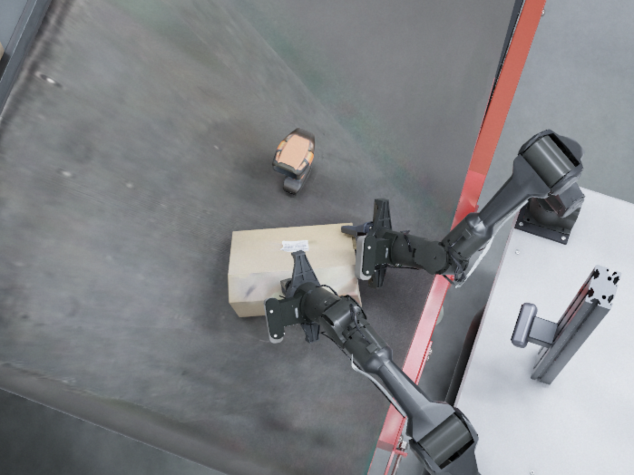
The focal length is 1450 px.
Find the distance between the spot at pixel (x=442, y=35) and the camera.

2.89 m.

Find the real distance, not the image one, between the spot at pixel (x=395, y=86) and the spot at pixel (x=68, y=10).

0.67 m.

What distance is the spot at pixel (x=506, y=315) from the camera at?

2.79 m.

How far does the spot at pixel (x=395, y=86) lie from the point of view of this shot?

2.86 m.

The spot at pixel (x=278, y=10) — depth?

2.91 m.

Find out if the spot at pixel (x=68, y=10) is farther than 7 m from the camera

No.

